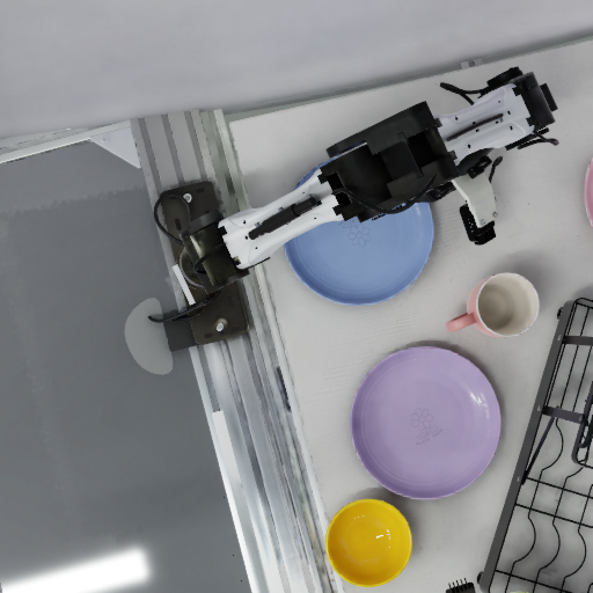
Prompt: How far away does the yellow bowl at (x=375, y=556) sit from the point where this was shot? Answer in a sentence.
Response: The camera is separated from the yellow bowl at (x=375, y=556) by 2.19m.

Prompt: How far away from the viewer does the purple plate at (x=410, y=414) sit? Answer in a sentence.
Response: The purple plate at (x=410, y=414) is at a depth of 2.20m.

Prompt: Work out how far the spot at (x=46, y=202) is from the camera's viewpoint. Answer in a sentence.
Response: The spot at (x=46, y=202) appears at a camera distance of 2.17m.

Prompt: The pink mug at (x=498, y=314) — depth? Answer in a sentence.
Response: The camera sees the pink mug at (x=498, y=314) at a depth of 2.22m.

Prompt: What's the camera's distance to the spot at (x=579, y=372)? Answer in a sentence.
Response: From the lens, the spot at (x=579, y=372) is about 2.23m away.

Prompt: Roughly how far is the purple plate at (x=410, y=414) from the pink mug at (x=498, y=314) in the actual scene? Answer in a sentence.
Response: The pink mug at (x=498, y=314) lies at a distance from the purple plate at (x=410, y=414) of about 0.18m.

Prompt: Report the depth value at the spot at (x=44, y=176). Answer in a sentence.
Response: The photo places the spot at (x=44, y=176) at a depth of 2.17m.

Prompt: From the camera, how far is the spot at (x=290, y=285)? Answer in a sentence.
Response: The distance from the camera to the spot at (x=290, y=285) is 2.20m.

